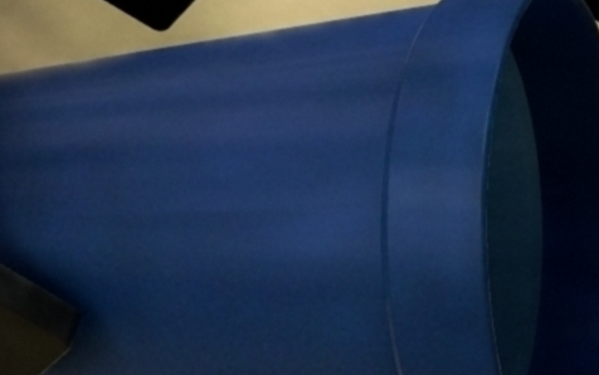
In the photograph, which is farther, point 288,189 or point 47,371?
point 47,371

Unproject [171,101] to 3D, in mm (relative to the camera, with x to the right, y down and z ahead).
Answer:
(-21, -14, 378)

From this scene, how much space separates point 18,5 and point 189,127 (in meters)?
0.159

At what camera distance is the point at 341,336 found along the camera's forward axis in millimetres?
357

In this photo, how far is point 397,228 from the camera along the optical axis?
34.7 cm

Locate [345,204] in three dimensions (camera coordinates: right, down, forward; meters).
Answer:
(0.007, 0.003, 0.353)

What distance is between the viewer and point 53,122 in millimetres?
388

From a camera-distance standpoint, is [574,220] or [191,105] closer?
[191,105]

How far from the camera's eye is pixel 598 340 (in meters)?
0.412

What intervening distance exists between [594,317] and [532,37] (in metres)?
0.054

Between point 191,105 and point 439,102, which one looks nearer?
point 439,102

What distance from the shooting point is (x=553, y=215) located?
42.0cm

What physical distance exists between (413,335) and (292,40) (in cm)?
6.0

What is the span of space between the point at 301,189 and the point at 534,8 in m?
0.061

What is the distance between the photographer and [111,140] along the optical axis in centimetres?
37.9

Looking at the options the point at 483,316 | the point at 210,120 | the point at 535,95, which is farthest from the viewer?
the point at 535,95

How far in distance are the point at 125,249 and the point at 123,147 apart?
17 mm

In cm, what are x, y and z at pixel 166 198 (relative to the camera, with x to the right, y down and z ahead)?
(-2.2, 0.2, 37.0)

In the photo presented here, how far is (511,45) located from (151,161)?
73mm

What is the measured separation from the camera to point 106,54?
502 mm

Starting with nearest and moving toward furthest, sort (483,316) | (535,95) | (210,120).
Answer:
(483,316) < (210,120) < (535,95)

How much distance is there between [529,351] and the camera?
41.4 centimetres

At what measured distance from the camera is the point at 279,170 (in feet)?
1.182
